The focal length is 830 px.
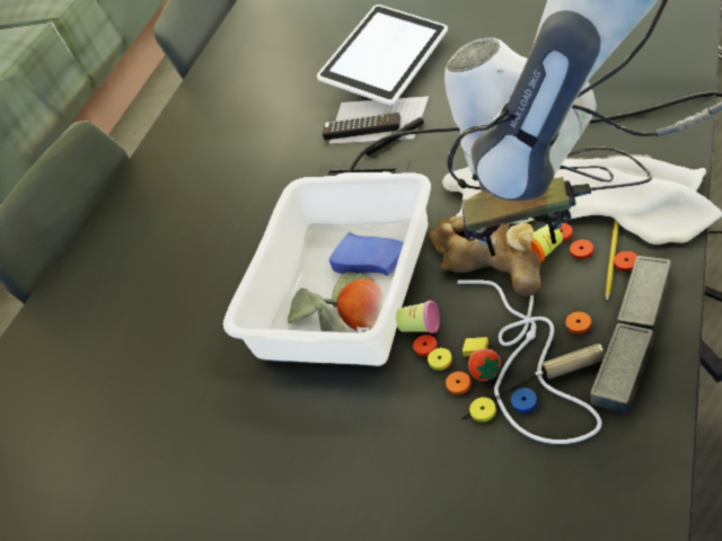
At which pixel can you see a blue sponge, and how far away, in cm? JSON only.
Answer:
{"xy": [362, 253], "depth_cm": 140.6}

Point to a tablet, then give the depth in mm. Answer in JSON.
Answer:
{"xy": [398, 41], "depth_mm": 1781}

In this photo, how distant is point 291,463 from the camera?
3.914 ft

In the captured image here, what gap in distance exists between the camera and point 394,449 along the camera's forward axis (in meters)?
1.160

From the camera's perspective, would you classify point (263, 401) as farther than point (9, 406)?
No

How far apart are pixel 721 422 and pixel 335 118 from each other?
1.076 m

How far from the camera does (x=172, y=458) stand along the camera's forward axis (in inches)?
49.70

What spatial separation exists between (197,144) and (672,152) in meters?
0.992

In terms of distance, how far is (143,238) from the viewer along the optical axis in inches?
65.31

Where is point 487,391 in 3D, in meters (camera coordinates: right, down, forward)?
(0.181, 0.173, 1.180)

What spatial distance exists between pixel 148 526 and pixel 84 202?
840 millimetres

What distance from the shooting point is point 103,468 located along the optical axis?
128.8 cm

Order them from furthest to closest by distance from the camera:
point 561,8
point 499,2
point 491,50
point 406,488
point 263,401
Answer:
point 499,2 > point 263,401 > point 406,488 > point 491,50 > point 561,8

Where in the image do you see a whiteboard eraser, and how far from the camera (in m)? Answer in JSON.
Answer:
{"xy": [650, 286], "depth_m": 1.189}

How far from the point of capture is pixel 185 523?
1.176 m

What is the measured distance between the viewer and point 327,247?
1481 millimetres

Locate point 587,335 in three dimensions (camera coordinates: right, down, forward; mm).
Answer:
(327, 94, 1197)

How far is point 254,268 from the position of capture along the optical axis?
1.338m

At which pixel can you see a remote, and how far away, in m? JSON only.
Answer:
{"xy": [373, 126], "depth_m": 1.656}

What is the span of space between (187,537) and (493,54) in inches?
30.17

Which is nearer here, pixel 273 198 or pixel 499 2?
pixel 273 198
